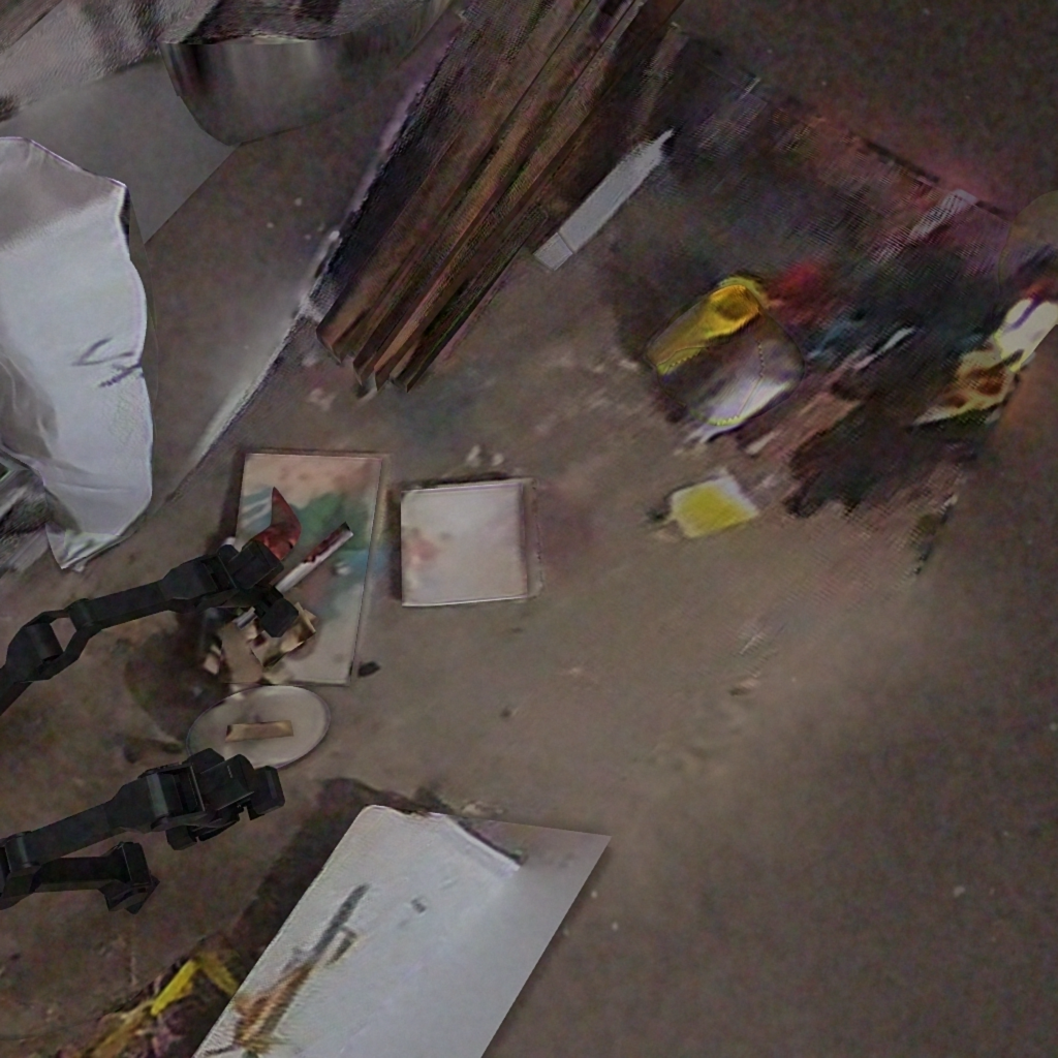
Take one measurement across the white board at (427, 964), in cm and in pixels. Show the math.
Real size ≈ 37.2 cm
Opposite edges: (311, 884), (504, 1017)
Size in pixels = √((504 - 311)² + (1017 - 884)²) = 234 px
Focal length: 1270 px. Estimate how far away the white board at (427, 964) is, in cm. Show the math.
Depth = focal length · real size / size in pixels = 1270 · 37.2 / 234 = 201.9 cm
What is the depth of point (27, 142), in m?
1.918
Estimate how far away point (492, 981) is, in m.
2.008
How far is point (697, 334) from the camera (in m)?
2.527
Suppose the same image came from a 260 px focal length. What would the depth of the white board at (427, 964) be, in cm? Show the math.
Depth = focal length · real size / size in pixels = 260 · 37.2 / 234 = 41.3 cm
